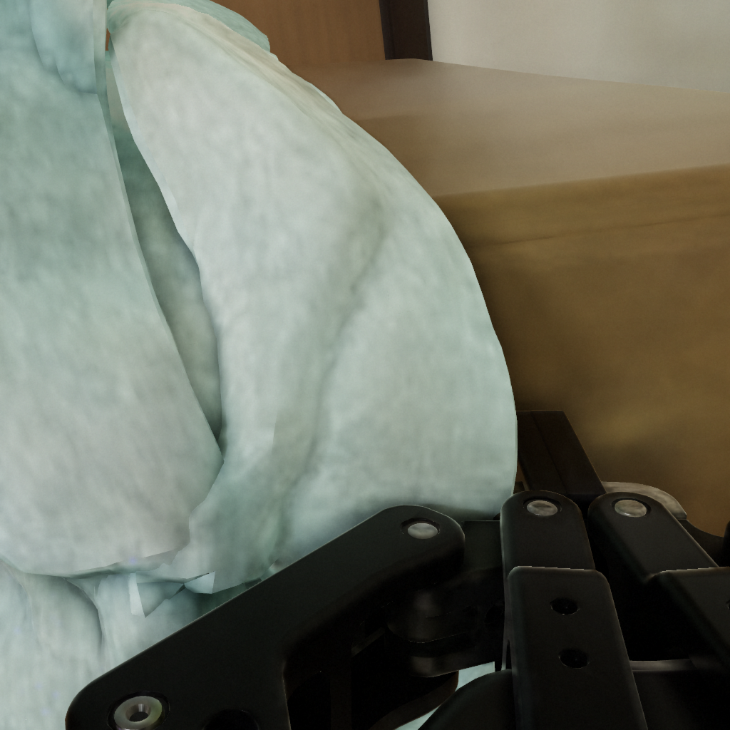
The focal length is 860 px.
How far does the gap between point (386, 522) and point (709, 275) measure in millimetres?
101

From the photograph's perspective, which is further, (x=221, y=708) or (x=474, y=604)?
(x=474, y=604)

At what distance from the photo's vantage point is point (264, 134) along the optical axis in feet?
0.407

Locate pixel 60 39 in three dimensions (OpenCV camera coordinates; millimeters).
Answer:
(-45, -48, 127)

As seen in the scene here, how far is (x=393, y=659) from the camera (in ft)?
0.407

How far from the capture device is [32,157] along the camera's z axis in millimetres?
114

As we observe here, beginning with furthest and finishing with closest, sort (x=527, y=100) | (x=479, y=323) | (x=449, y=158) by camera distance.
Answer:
(x=527, y=100)
(x=449, y=158)
(x=479, y=323)

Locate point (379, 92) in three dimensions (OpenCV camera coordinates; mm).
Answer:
(7, -125, 393)

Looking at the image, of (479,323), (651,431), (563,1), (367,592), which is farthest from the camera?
(563,1)

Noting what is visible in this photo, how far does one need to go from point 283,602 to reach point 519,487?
53mm

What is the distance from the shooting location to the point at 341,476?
0.124 meters

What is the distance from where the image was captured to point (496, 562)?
0.122 metres

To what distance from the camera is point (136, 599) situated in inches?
4.66

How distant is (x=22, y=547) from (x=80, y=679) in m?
0.030

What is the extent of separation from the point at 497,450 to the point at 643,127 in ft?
0.477

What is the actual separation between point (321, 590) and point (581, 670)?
3.4 centimetres

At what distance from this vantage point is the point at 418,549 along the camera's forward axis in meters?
0.115

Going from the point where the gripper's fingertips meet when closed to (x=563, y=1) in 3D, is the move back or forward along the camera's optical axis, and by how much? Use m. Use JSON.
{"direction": "forward", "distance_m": 0.342}

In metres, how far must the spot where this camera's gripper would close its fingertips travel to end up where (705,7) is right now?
0.312

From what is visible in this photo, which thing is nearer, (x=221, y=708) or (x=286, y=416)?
(x=221, y=708)

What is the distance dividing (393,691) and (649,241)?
0.105 m

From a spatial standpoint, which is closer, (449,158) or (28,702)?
(28,702)

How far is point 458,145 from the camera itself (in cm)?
23.2

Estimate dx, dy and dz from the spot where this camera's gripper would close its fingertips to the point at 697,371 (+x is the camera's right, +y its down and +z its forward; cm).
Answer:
(4.0, -1.7, 1.7)

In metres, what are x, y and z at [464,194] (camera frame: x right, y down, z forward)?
(0.020, -0.035, 0.175)

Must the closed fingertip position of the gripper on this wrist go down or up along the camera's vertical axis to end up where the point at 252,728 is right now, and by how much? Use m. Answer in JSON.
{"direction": "down", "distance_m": 0.019}

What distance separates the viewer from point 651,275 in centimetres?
17.8
